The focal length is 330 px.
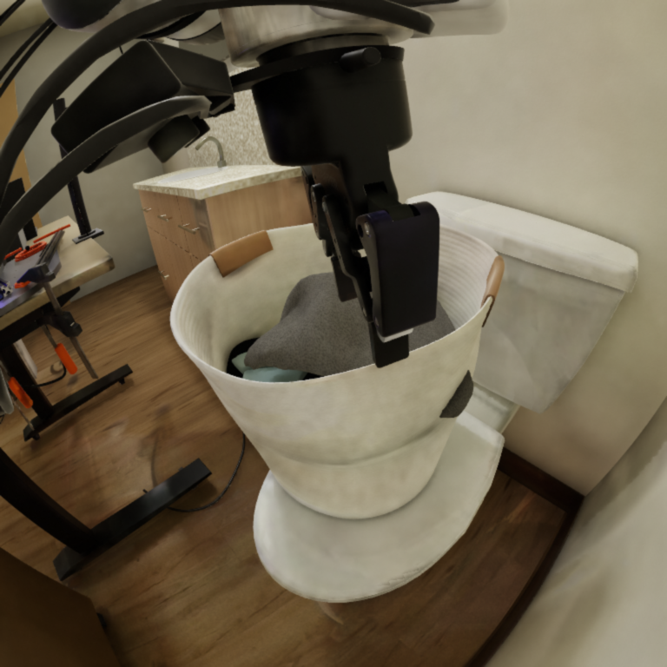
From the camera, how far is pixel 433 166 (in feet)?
2.338

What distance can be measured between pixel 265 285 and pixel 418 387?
1.149ft

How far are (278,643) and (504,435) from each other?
0.881m

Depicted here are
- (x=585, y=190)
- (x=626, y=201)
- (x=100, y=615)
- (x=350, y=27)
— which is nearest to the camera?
(x=350, y=27)

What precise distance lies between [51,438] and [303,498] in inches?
55.47

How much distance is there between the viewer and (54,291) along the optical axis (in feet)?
1.387

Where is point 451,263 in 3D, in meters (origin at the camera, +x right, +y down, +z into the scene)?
(0.185, -0.110, 0.486)

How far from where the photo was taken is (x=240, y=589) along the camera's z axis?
26.97 inches

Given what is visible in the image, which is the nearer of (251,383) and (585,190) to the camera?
(251,383)

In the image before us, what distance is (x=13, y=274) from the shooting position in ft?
1.586

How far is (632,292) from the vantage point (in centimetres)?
46.8

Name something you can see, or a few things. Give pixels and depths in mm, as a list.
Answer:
- white toilet (607, 260): 386 mm

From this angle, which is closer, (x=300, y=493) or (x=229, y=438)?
(x=300, y=493)

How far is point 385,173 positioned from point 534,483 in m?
1.107

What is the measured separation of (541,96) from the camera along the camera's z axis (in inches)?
17.21

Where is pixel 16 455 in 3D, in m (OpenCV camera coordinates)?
(-1.487, 0.573, 0.956)

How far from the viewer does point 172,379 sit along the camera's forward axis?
4.641ft

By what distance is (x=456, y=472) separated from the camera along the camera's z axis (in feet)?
1.725
